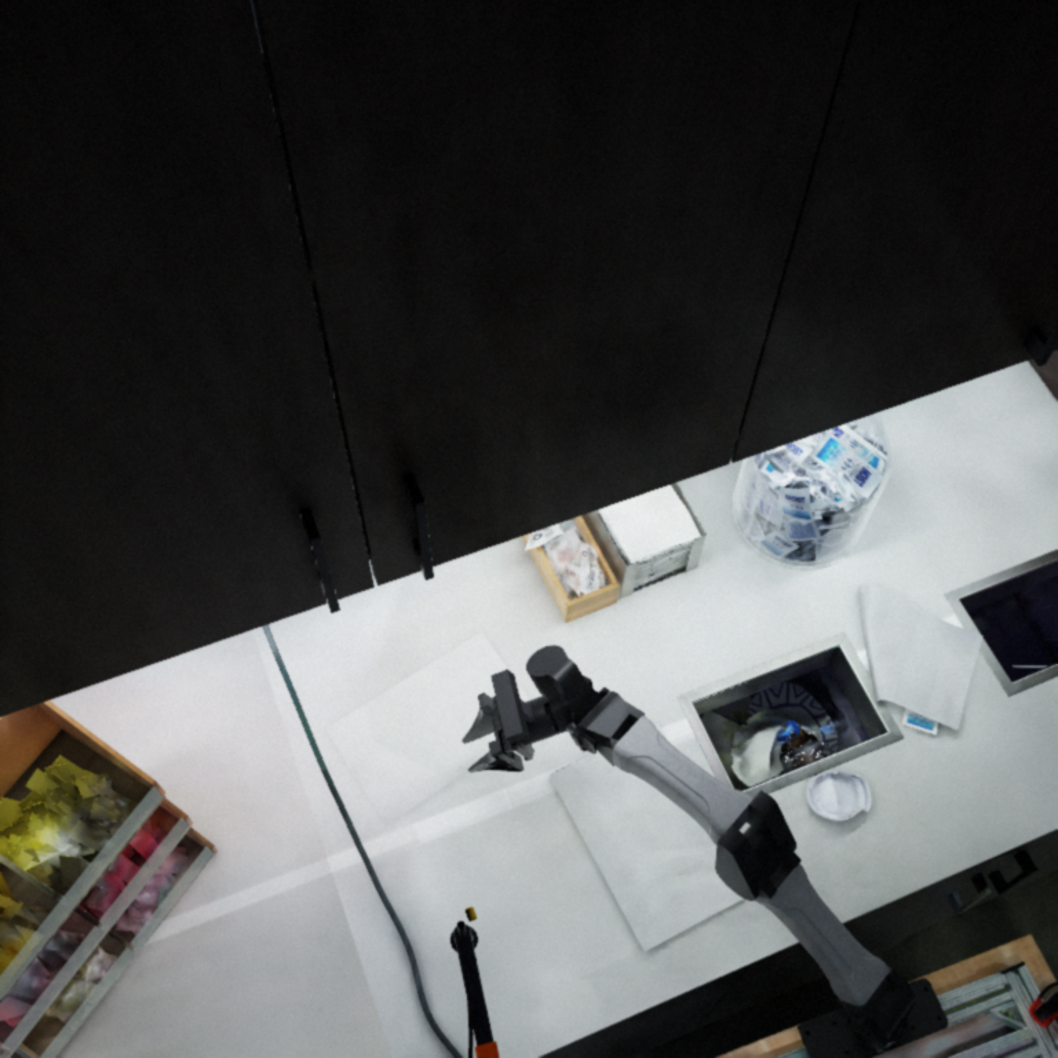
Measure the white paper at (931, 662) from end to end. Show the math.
Real span: about 17.0 cm
Edges: (864, 640), (971, 676)
Apparent span = sqrt((971 - 864)^2 + (676 - 640)^2) = 113 px
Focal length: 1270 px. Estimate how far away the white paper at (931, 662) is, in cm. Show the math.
Depth = focal length * real span / apparent span = 1270 * 17.0 / 113 = 191.1 cm
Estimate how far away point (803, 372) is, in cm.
131.1
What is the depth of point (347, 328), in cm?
97.5
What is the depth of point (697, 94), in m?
0.91
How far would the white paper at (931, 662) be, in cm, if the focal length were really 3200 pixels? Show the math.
Depth = focal length * real span / apparent span = 3200 * 17.0 / 113 = 481.4 cm
